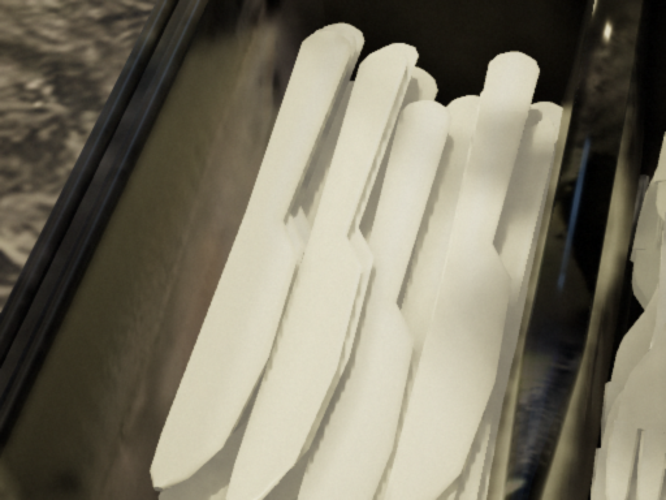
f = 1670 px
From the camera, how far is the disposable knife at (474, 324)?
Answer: 362 mm
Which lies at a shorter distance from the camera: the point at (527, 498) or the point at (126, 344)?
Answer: the point at (527, 498)
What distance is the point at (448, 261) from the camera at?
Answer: 376 mm
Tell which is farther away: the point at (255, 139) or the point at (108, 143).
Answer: the point at (255, 139)
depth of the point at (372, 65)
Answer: 421 mm
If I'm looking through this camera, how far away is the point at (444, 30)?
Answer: 444 mm
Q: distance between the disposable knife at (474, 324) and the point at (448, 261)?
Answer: 20 mm
